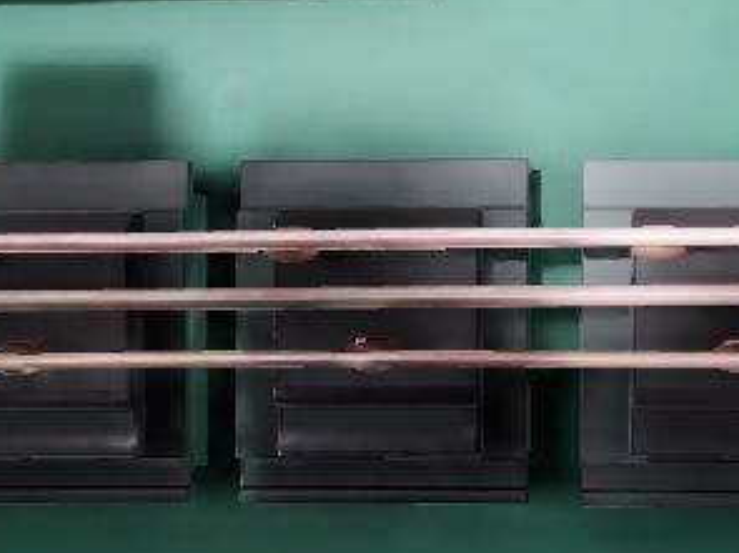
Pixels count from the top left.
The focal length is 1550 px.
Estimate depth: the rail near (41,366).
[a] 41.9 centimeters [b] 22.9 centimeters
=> [b] 22.9 centimeters
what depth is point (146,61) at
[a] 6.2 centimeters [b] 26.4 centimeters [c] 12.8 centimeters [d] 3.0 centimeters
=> [b] 26.4 centimeters
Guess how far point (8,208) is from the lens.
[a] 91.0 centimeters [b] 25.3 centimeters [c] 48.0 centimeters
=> [b] 25.3 centimeters
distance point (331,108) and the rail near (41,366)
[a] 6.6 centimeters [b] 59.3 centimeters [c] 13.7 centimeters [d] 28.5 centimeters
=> [a] 6.6 centimeters
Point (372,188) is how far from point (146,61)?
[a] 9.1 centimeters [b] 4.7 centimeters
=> [b] 4.7 centimeters
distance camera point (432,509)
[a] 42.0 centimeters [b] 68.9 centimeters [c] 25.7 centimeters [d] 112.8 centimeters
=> [c] 25.7 centimeters
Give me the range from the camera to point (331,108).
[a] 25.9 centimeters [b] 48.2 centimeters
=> [a] 25.9 centimeters
